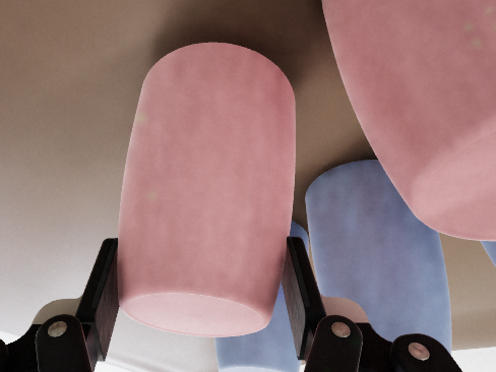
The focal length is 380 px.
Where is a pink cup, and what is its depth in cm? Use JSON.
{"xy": [225, 161], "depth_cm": 13.1}
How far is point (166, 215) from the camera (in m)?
0.123
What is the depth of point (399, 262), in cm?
19.5
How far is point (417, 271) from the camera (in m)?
0.193
